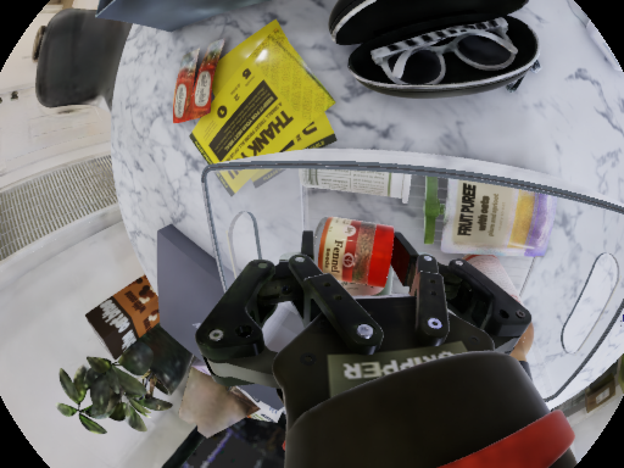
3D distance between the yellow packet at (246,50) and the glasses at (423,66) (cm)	17.0
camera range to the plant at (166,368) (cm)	46.6
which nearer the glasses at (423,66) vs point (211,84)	glasses at (423,66)
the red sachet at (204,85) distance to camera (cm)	21.3
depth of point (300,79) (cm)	18.8
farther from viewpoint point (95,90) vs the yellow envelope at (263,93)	point (95,90)
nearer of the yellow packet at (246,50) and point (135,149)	yellow packet at (246,50)
